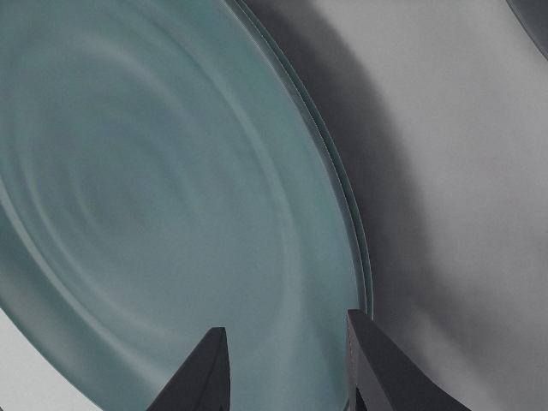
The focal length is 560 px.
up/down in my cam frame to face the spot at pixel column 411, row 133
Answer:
up
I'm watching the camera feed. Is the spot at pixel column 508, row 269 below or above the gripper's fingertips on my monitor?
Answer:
above
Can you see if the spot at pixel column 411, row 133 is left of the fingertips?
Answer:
no
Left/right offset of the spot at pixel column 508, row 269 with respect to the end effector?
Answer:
right: 4.9 cm
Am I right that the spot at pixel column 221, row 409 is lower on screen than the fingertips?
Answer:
yes
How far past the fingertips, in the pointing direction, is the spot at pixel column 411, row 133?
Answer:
2.6 cm
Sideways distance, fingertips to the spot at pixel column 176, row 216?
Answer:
left: 3.0 cm
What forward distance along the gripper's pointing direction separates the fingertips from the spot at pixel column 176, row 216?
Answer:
5.4 cm
